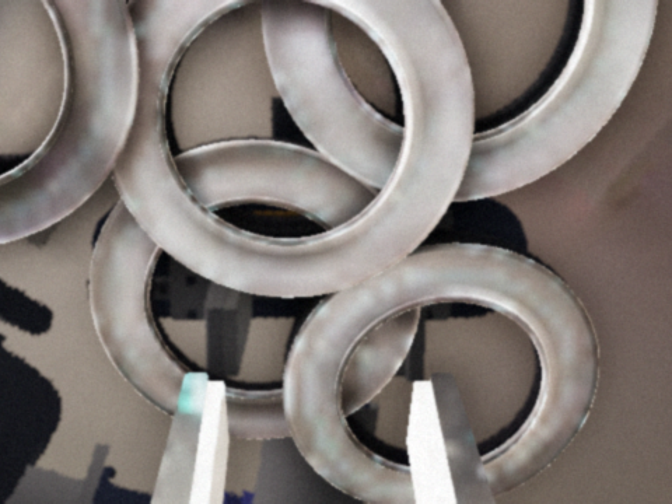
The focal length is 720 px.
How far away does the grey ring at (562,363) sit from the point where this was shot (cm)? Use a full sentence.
The distance between the lens and the grey ring at (562,363) is 15.2 centimetres.

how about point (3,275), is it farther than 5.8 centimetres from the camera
Yes.

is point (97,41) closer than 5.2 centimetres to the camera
No.

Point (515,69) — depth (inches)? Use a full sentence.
The estimated depth of point (515,69) from the camera is 5.1 inches.

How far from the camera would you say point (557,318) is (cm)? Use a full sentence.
From the viewpoint of this photo, point (557,318) is 14.8 centimetres away.

